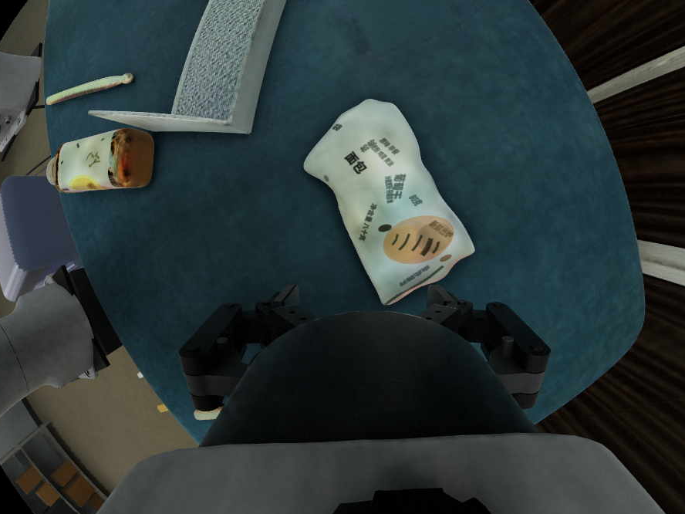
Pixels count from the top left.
Going straight from the drumstick at (113, 82) to the bottle at (115, 165) covers 0.154 metres.
Ranking the point at (345, 380) and the point at (611, 52) by depth, the farther comes out as the point at (611, 52).
The distance from the camera to the bottle at (115, 165) is 0.206 metres.
Measured from the camera, the farther of the drumstick at (113, 82) and the point at (223, 322) is the drumstick at (113, 82).
The z-distance from the camera to the white snack bag at (369, 191) is 0.230 metres.
Of the point at (402, 153) and the point at (73, 278), the one with the larger depth is the point at (73, 278).
